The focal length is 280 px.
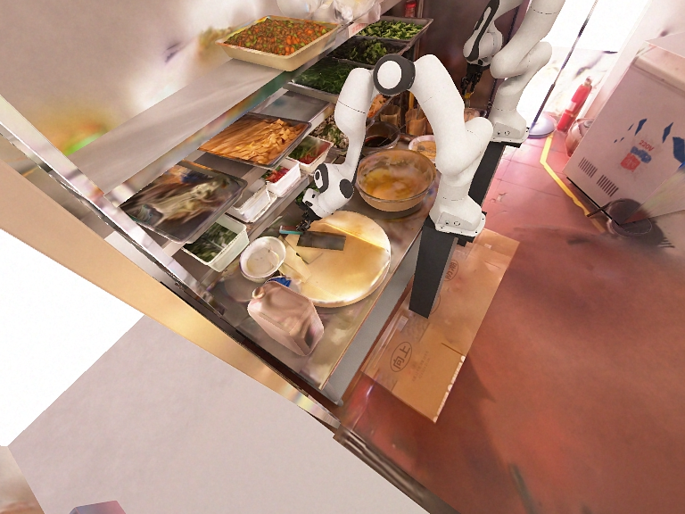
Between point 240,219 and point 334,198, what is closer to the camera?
point 334,198

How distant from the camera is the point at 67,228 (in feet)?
0.718

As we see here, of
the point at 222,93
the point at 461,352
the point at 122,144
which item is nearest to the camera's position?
the point at 122,144

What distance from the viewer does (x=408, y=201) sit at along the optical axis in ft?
4.119

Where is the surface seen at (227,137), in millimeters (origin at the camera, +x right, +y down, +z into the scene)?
(-438, -455, 1084)

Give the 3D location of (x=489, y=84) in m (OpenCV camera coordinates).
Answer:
(0.851, -1.001, 1.645)

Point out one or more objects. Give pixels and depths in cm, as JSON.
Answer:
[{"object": "grey metal tray", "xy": [410, 41], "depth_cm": 140.7}, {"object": "round chopping board", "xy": [358, 276], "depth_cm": 116.5}, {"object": "cleaver", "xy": [317, 239], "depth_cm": 129.1}, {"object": "white box", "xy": [239, 245], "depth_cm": 105.3}]

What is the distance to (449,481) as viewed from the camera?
141.2 centimetres

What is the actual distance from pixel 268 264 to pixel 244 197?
317mm

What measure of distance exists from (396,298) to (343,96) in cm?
123.3

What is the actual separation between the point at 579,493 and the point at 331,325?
1450 mm

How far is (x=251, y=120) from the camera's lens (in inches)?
44.84

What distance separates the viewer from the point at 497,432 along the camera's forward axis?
1.503 meters

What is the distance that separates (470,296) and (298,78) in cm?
166.5

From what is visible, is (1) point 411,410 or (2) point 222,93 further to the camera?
(1) point 411,410

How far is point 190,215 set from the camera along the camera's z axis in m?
0.885

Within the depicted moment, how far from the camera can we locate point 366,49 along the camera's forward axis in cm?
137.5

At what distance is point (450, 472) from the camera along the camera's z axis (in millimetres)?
1431
